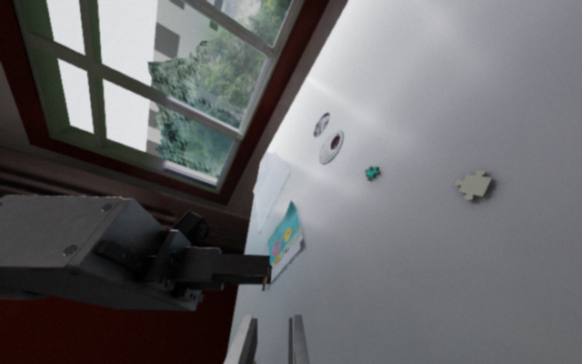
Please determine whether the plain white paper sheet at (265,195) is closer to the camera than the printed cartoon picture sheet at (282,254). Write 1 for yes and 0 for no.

0

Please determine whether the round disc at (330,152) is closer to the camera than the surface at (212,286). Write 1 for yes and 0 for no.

0

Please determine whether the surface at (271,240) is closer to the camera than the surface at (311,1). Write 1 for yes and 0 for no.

1

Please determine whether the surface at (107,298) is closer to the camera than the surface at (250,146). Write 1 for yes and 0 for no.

1

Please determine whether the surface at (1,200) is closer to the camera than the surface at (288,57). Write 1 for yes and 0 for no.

1

